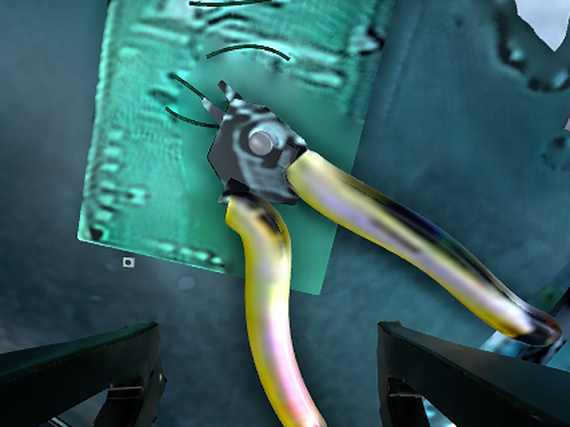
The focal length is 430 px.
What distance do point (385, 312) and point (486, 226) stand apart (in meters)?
0.043

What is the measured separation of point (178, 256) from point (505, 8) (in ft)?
0.394

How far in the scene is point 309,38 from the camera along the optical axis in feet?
0.397

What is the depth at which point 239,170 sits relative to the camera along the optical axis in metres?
0.123

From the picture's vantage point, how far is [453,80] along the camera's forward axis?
126 mm

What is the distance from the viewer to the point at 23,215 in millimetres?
137

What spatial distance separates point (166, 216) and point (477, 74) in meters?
0.102

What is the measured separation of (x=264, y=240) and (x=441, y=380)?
7.1 centimetres

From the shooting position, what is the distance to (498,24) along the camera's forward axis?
0.401ft

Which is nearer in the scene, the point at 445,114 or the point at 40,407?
the point at 40,407

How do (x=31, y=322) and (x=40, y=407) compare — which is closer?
(x=40, y=407)

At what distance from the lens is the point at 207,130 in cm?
12.7

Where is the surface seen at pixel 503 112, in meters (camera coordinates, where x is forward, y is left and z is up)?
(0.128, -0.065, 0.030)

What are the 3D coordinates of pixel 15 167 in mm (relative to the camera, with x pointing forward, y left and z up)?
(134, 82, 14)

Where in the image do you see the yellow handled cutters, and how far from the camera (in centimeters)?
(254, 159), 12.2 centimeters

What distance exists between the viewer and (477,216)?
13.5 centimetres

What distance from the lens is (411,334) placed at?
0.273ft

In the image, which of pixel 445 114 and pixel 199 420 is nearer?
pixel 445 114
